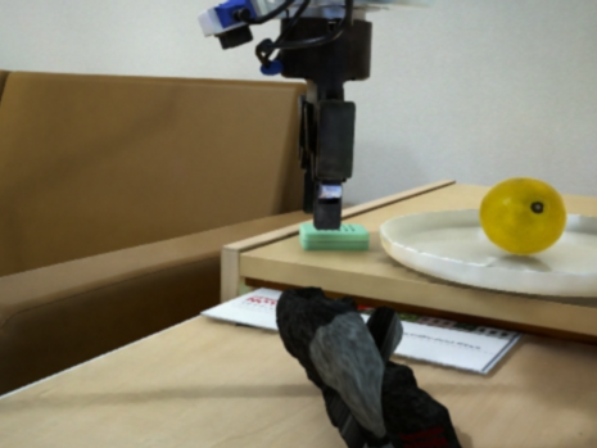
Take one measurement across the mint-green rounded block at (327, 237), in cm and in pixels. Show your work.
Actual size ≈ 6.0 cm
Endpoints: (299, 237), (369, 237)
Size in the image = 369 - 299 = 70 px
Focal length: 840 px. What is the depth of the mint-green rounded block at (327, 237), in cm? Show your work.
Distance = focal length · actual size / size in the image = 840 · 6.0 / 70 = 72.0 cm
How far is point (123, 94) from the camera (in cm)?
129.3
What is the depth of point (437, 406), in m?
0.43
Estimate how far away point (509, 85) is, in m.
1.30
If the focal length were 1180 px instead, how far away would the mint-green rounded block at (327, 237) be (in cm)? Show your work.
Distance = focal length · actual size / size in the image = 1180 · 6.0 / 70 = 101.1 cm
